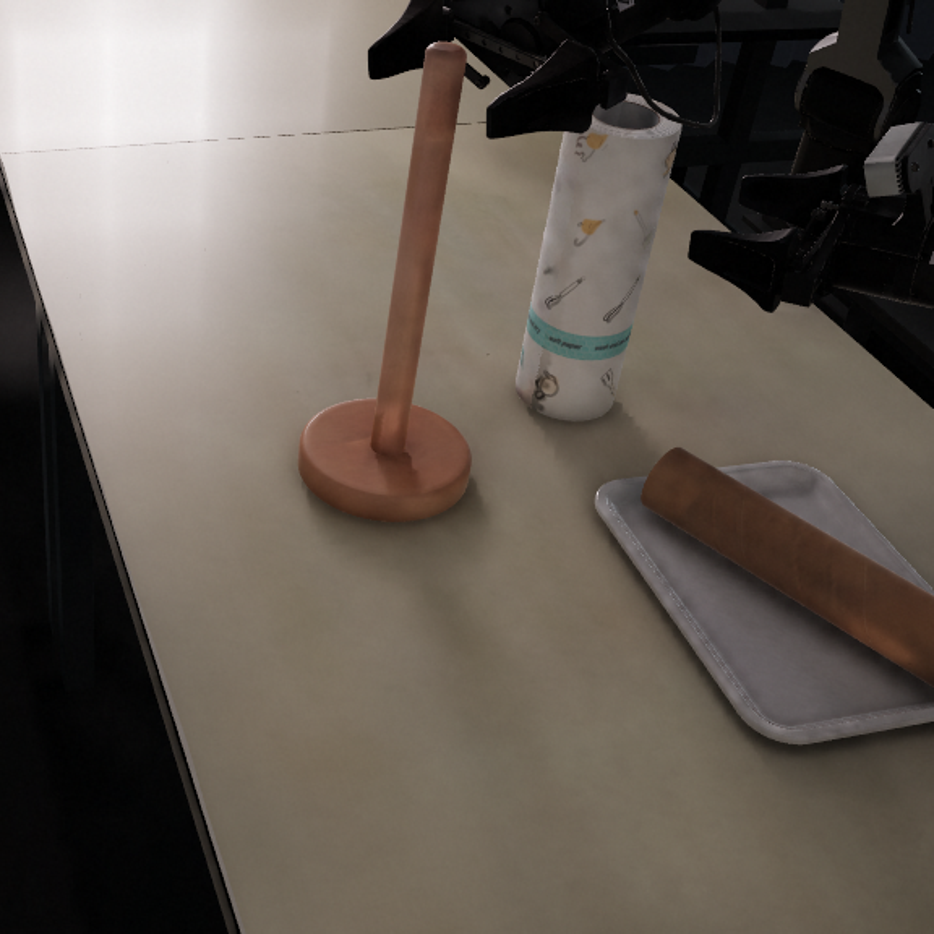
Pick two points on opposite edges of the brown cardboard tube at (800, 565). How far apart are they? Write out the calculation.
Real span ≈ 5.0 cm
Edges: (783, 593), (822, 530)
Span in pixels = sqrt((822 - 783)^2 + (593 - 530)^2) = 74 px
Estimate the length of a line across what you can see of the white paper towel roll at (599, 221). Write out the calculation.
Real span ≈ 25.6 cm
Edges: (551, 418), (631, 94)
Span in pixels = sqrt((631 - 551)^2 + (418 - 94)^2) = 334 px
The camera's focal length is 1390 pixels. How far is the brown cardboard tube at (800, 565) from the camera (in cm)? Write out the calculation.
Distance = focal length * real span / span in pixels = 1390 * 5.0 / 74 = 93.9 cm
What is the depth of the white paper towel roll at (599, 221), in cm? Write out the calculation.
Distance = focal length * real span / span in pixels = 1390 * 25.6 / 334 = 106.5 cm
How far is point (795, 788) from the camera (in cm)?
82.0
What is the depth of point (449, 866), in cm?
75.5
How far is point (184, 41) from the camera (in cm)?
171.6
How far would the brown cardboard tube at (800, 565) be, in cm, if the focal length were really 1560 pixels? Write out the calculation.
Distance = focal length * real span / span in pixels = 1560 * 5.0 / 74 = 105.4 cm
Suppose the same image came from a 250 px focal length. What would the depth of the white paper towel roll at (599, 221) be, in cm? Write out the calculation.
Distance = focal length * real span / span in pixels = 250 * 25.6 / 334 = 19.2 cm
